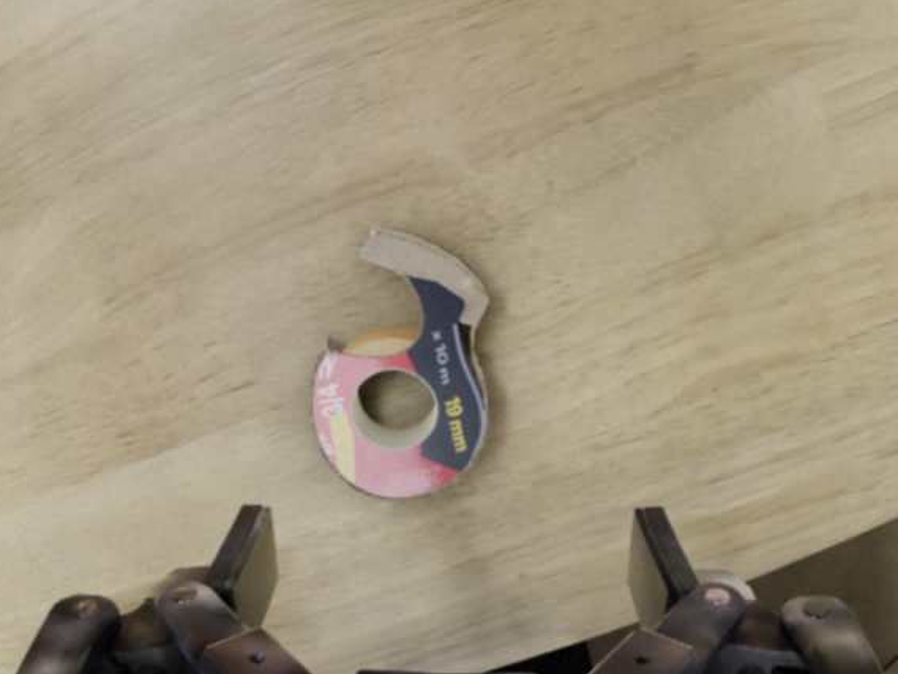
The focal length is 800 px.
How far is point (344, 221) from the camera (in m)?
0.266
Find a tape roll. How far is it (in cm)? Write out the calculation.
Location: (426, 469)
Edges: (365, 494), (456, 254)
Apparent size = √((456 - 365)² + (494 - 254)²) = 257 px
Physical size ≈ 8.8 cm
Distance from the camera = focal length × physical size / apparent size = 800 × 8.8 / 257 = 27.4 cm
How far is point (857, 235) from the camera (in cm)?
26.8
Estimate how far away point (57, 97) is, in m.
0.251
